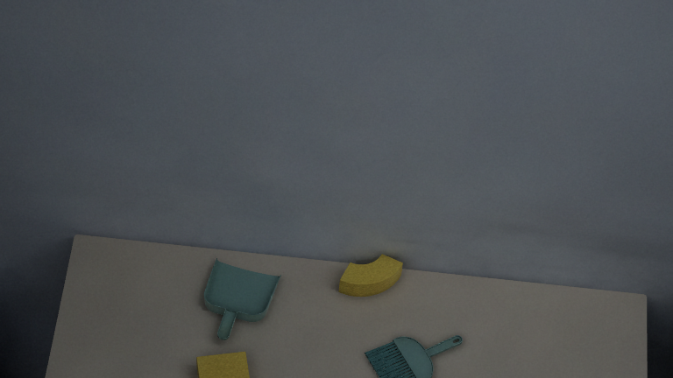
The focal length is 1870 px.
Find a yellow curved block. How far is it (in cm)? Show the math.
Pixel: (365, 276)
Opposite edges: (339, 285), (402, 268)
Size in the image = √((402 − 339)² + (285 − 268)²) = 65 px
Physical size ≈ 13.6 cm
Depth = focal length × physical size / size in the image = 1870 × 13.6 / 65 = 391.3 cm
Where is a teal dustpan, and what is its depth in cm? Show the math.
Pixel: (227, 287)
Opposite edges: (204, 291), (266, 312)
Size in the image = √((266 − 204)² + (312 − 291)²) = 65 px
Physical size ≈ 14.0 cm
Depth = focal length × physical size / size in the image = 1870 × 14.0 / 65 = 402.8 cm
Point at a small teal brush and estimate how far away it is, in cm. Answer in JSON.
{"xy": [415, 356], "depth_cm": 379.0}
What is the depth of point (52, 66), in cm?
346.5
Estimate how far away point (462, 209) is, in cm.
372.4
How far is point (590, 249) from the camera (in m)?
3.800
